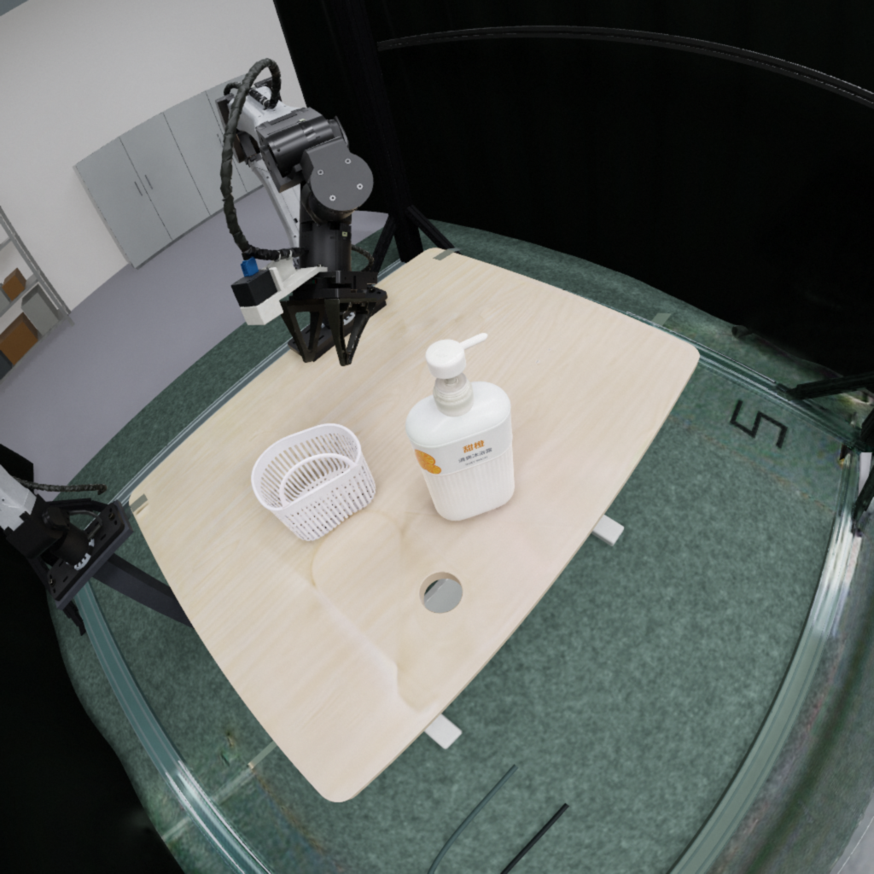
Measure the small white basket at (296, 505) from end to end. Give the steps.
Real size ≈ 12.8 cm
Edge pixels: (269, 510), (360, 446)
Apparent size = √((360 - 269)² + (510 - 446)²) = 111 px
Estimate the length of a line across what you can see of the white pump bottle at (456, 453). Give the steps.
Real size ≈ 9.5 cm
Edge pixels: (420, 466), (511, 435)
Apparent size = √((511 - 420)² + (466 - 435)²) = 96 px
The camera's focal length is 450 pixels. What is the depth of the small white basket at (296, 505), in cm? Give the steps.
Depth = focal length · real size / apparent size = 450 · 12.8 / 111 = 51.9 cm
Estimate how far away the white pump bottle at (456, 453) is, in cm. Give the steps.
Depth = focal length · real size / apparent size = 450 · 9.5 / 96 = 44.5 cm
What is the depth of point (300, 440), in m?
0.543
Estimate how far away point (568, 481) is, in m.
0.536
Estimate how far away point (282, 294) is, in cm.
39.0
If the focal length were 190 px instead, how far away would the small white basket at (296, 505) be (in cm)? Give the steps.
Depth = focal length · real size / apparent size = 190 · 12.8 / 111 = 21.9 cm
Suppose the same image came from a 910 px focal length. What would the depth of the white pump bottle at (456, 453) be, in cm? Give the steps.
Depth = focal length · real size / apparent size = 910 · 9.5 / 96 = 90.1 cm
